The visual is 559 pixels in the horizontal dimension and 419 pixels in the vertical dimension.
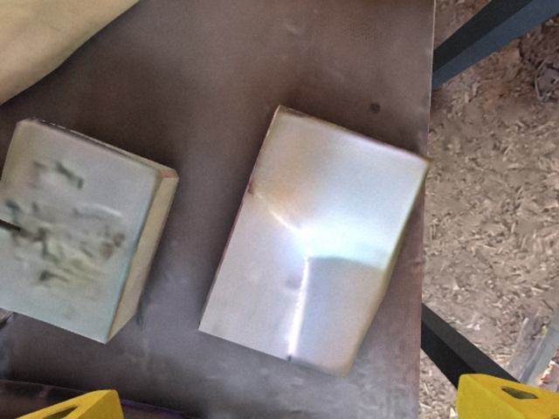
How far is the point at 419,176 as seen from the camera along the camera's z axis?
6.14 inches

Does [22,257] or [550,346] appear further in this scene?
[550,346]

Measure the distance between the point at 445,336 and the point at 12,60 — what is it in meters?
0.541

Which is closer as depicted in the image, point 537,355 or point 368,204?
point 368,204

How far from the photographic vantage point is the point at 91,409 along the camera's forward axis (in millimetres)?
75

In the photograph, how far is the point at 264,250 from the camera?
0.157 metres

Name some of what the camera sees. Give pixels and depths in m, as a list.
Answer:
- small wooden block (64, 249): 0.138 m
- pale rectangular block (350, 220): 0.157 m

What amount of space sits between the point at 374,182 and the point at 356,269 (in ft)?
0.148

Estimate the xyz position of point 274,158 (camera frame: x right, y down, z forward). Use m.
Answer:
(-0.002, -0.025, 0.153)

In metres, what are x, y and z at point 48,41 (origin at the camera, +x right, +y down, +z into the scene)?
(-0.109, -0.079, 0.145)

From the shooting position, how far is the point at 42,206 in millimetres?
136

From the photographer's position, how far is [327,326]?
162mm

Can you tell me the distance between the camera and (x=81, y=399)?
7.9cm

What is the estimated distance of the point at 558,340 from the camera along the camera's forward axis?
921 mm

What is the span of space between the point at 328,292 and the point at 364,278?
2.0 centimetres

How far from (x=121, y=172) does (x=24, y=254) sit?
0.186 ft

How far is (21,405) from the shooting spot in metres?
0.156

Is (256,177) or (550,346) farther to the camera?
(550,346)
